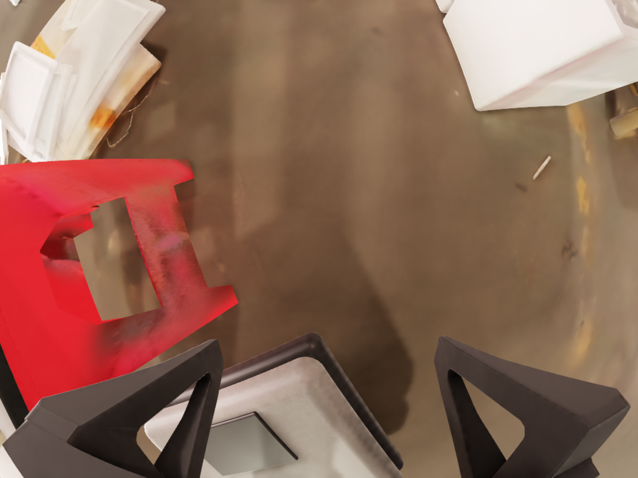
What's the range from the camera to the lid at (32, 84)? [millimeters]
The estimated depth of the lid at (32, 84) from the camera is 422 millimeters.
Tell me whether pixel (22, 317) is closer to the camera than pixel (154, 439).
yes
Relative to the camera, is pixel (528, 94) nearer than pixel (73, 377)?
no
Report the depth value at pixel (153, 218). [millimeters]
Pixel (153, 218) lies at roughly 402 millimeters from the camera.
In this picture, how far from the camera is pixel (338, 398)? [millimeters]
The photo places pixel (338, 398) at a depth of 466 millimeters.
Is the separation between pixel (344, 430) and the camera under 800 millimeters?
yes
